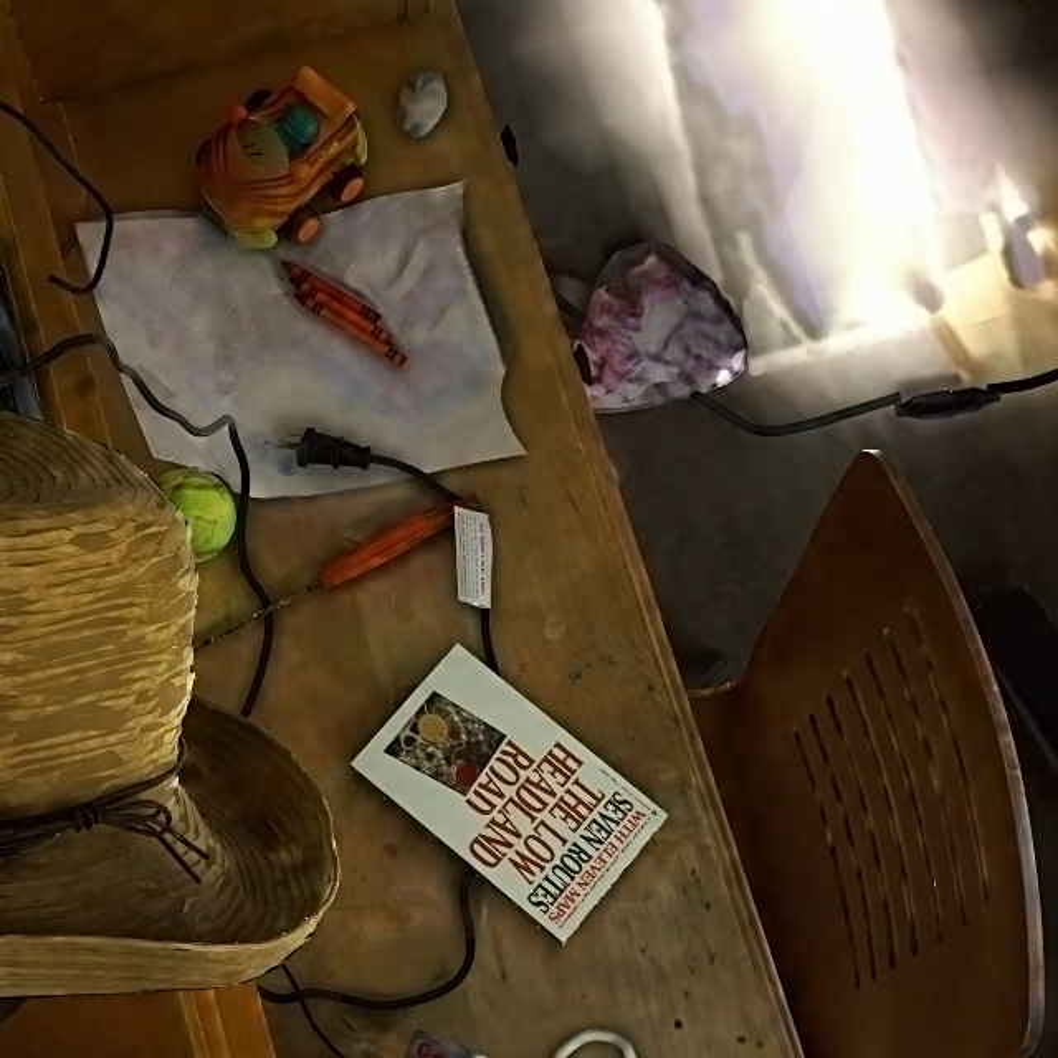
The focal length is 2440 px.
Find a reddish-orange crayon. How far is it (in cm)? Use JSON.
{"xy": [306, 275], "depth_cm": 166.9}
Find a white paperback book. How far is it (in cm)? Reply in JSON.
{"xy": [473, 789], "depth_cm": 154.6}
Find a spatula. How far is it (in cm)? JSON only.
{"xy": [366, 557], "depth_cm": 160.2}
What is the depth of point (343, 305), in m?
1.664
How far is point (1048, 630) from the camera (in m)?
2.263
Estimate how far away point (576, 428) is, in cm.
165.2
